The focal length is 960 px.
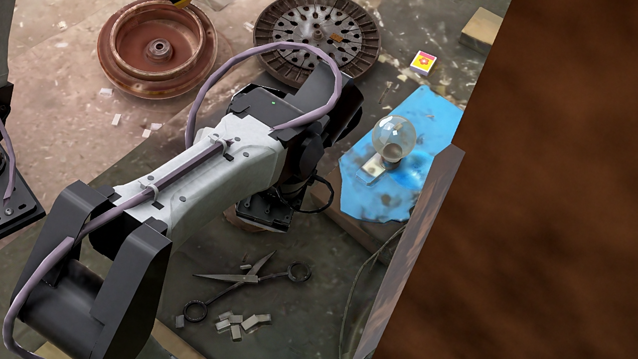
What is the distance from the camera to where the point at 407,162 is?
1261 millimetres

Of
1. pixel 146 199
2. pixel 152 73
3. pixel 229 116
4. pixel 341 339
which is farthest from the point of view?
pixel 152 73

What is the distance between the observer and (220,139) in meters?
0.790

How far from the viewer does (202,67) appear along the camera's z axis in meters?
1.422

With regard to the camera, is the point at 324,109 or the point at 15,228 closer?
the point at 324,109

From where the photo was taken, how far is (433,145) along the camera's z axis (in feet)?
4.203

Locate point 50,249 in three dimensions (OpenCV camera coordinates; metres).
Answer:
(-0.199, 0.052, 0.710)

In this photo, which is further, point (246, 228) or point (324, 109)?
point (246, 228)

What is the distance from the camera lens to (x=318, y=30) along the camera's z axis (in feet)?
4.557

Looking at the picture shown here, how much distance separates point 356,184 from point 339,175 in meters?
0.026

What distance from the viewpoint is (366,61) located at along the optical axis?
1374 mm

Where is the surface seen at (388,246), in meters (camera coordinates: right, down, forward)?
(0.086, 0.083, 1.194)

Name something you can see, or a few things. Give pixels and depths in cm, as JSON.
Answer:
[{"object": "round reddish-brown housing", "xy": [160, 58], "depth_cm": 144.9}, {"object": "dark metal scissors", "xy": [253, 278], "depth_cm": 119.3}, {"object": "yellow pink matchbox", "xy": [421, 64], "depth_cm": 141.2}, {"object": "thin grey cable", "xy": [353, 286], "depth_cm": 115.8}]

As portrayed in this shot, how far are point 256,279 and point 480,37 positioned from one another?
1.697 feet

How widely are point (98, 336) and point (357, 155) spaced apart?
61.4 centimetres

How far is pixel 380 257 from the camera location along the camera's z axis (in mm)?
1226

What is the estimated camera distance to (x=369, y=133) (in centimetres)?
128.0

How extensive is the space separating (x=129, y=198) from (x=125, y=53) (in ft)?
2.557
